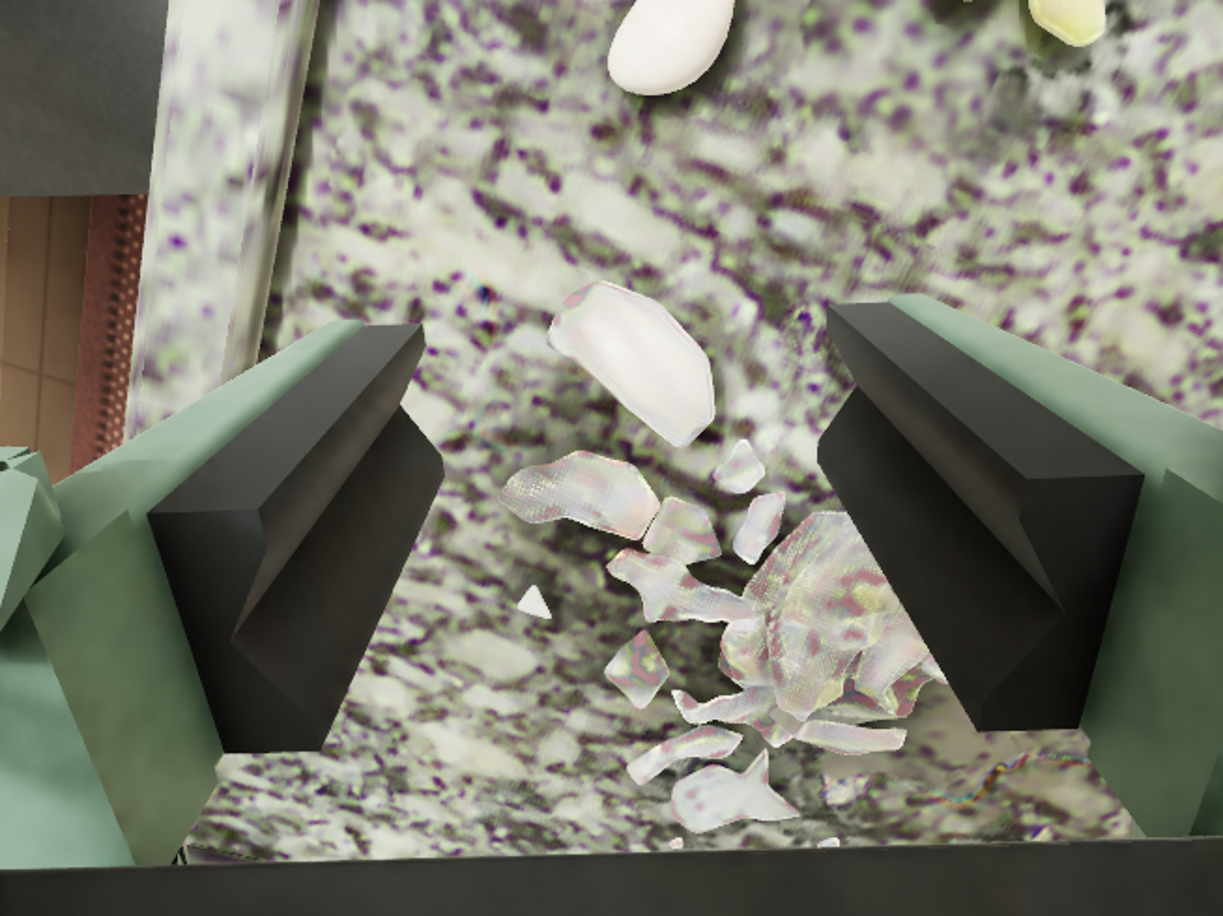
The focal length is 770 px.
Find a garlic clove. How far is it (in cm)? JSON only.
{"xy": [646, 352], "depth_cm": 13.1}
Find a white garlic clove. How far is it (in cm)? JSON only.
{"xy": [664, 60], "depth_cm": 11.7}
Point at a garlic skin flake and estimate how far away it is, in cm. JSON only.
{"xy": [823, 630], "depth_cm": 15.5}
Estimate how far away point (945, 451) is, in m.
0.06
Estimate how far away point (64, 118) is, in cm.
58.0
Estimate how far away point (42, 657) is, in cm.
4.2
